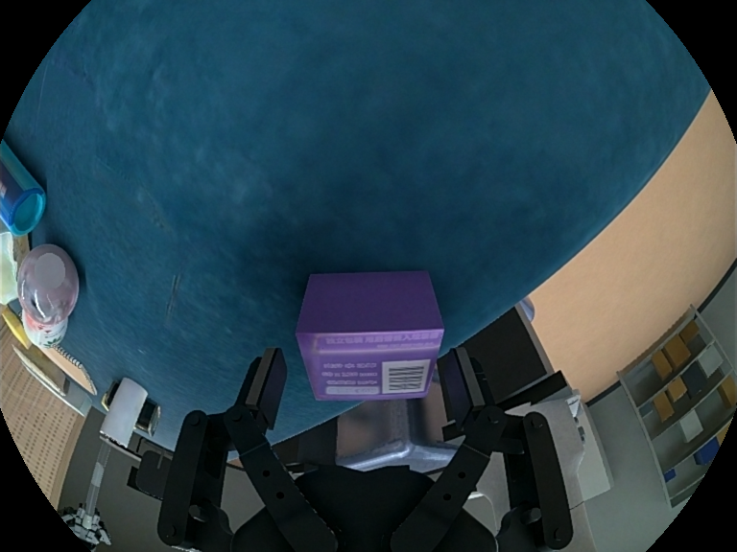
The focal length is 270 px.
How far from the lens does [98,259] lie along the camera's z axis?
0.138 meters

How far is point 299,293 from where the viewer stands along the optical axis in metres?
0.159

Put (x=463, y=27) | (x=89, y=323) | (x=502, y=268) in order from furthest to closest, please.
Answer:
1. (x=89, y=323)
2. (x=502, y=268)
3. (x=463, y=27)

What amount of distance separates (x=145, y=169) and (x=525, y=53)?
0.647 ft

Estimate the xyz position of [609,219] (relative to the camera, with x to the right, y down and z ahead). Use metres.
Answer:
(0.158, -0.037, 0.124)

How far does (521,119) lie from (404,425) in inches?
16.13

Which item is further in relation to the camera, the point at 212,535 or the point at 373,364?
the point at 373,364

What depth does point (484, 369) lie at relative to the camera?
310mm

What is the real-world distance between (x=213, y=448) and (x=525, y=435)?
0.127 m

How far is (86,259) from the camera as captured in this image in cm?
13.7

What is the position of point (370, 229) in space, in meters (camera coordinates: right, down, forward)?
(0.001, -0.023, 0.133)

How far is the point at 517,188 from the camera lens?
0.117m

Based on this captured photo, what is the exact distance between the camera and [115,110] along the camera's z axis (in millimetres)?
79

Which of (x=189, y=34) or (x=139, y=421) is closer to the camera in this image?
(x=189, y=34)

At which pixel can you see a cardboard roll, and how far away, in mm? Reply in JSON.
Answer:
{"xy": [122, 425], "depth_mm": 216}

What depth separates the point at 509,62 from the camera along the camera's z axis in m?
0.079

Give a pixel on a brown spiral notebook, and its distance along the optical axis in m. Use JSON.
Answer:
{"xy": [83, 379], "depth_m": 0.292}

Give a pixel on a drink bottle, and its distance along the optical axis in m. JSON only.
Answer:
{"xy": [63, 292], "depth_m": 0.116}

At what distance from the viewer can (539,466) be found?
65mm

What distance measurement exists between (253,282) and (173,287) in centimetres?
6.9

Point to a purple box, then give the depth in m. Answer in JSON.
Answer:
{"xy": [374, 333], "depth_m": 0.115}
